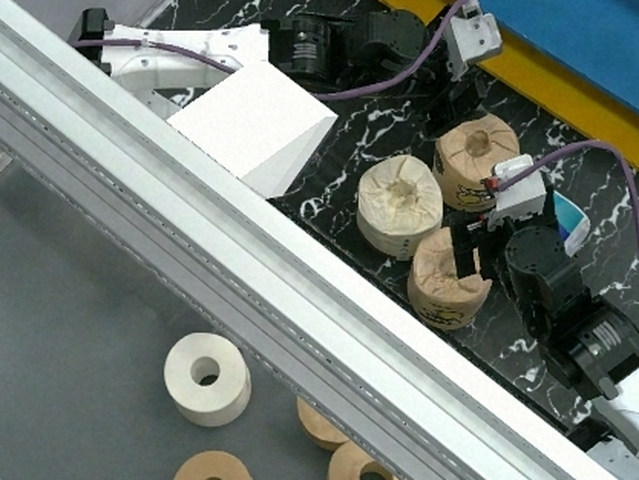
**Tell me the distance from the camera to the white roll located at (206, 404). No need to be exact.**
1.4 m

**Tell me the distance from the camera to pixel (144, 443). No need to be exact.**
1.5 m

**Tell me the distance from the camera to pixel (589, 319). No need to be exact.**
1.1 m

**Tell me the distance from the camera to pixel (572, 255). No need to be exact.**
1.6 m

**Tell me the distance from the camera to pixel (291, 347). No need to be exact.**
0.6 m

